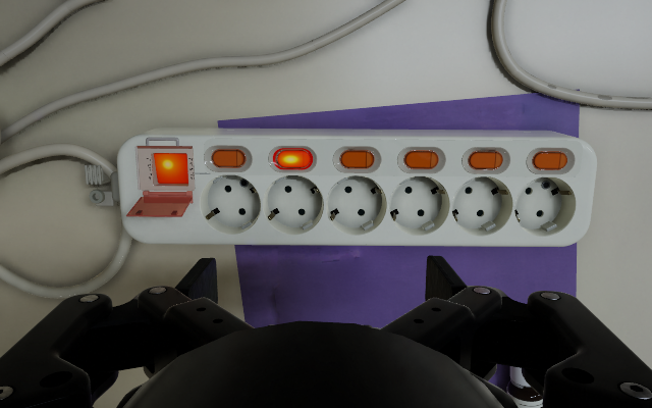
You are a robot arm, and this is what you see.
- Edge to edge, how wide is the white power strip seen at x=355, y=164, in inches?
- Around 3.1 inches
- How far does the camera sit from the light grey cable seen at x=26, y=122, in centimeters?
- Around 32.6 centimeters
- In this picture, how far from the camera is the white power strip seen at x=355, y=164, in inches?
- Around 11.7 inches
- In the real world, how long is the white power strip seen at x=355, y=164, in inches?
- Around 12.5 inches
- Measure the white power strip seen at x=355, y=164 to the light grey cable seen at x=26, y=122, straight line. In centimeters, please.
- Around 23.7 centimeters
